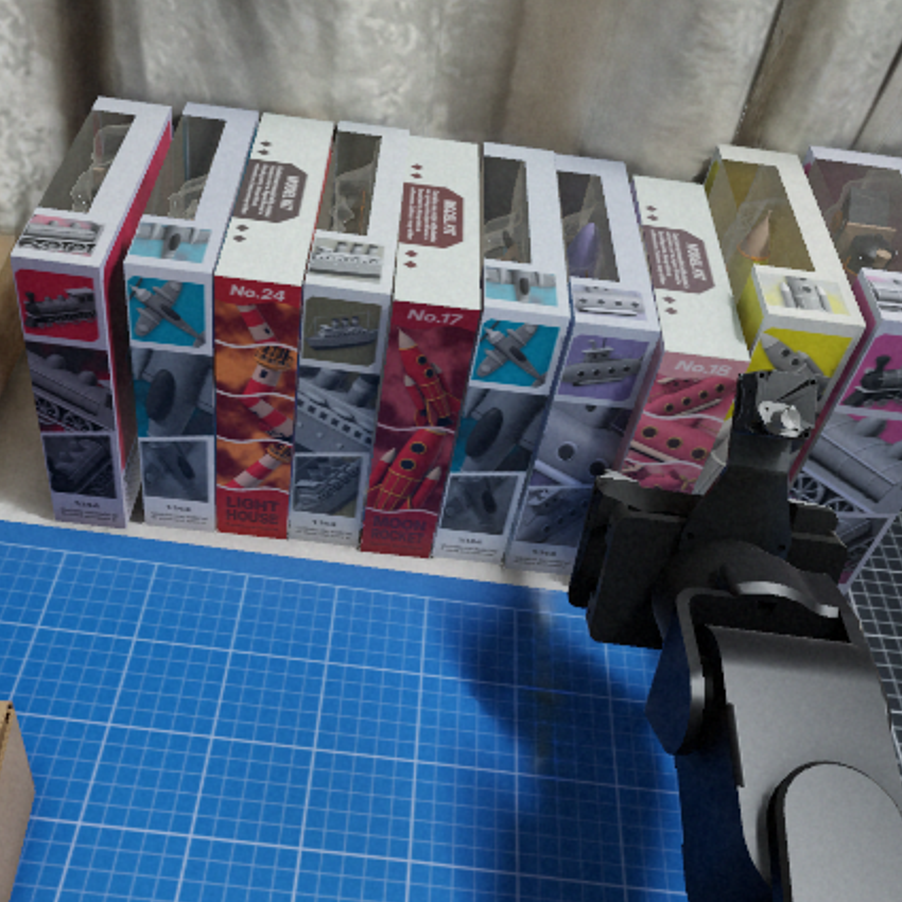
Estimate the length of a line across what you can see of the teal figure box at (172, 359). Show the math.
True span ≈ 23.2 cm
Opposite edges: (155, 526), (200, 104)
Span in the image = √((200 − 155)² + (526 − 104)²) = 424 px
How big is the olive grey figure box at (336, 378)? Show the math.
True span ≈ 23.3 cm
Opposite edges: (316, 542), (368, 125)
Span in the image = √((368 − 316)² + (542 − 125)²) = 420 px
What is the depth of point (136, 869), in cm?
46.8
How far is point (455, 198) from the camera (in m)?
0.553
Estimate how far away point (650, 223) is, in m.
0.561
